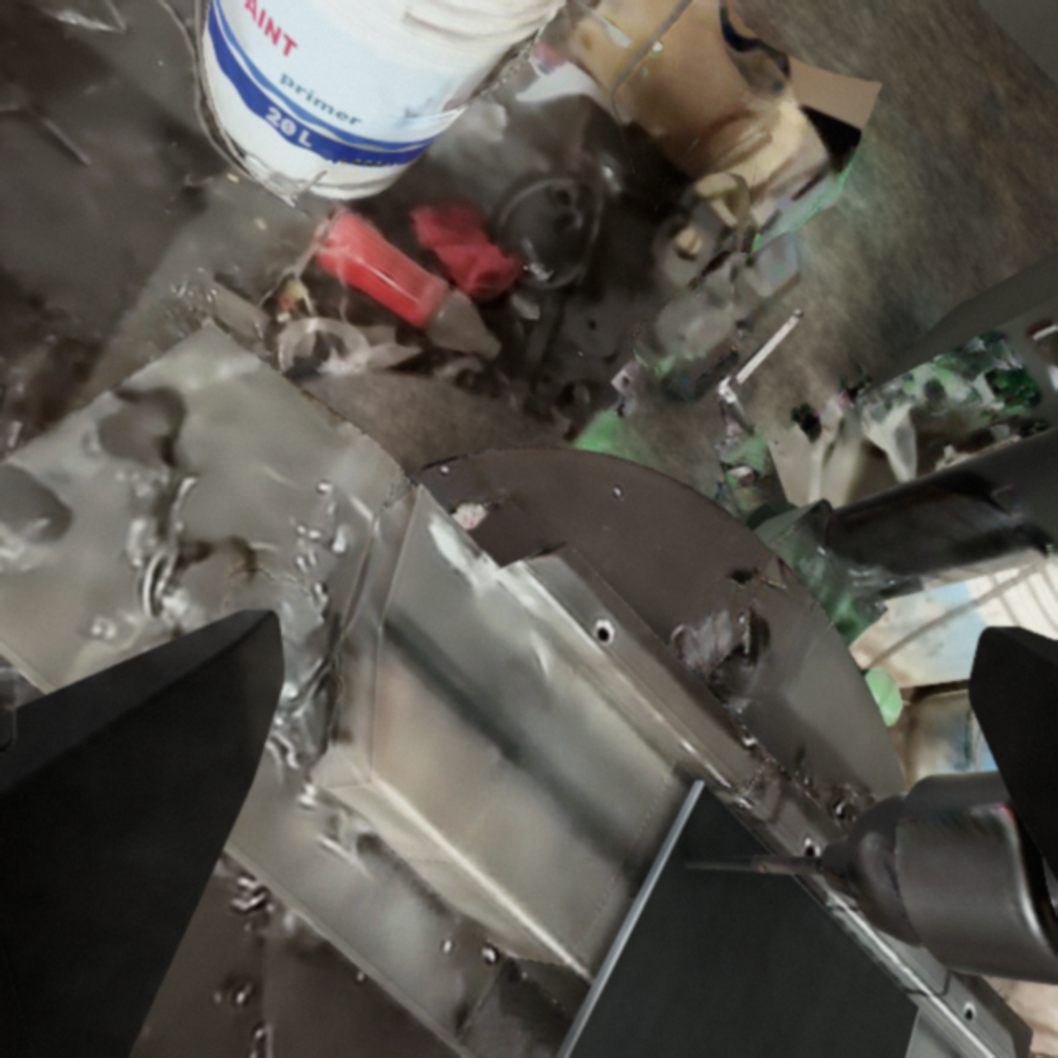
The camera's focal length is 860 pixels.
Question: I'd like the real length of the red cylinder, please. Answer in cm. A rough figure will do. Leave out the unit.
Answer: 22

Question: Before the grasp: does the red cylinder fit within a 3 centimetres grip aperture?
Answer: Nope.

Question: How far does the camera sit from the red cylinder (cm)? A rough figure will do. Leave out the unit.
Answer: 100

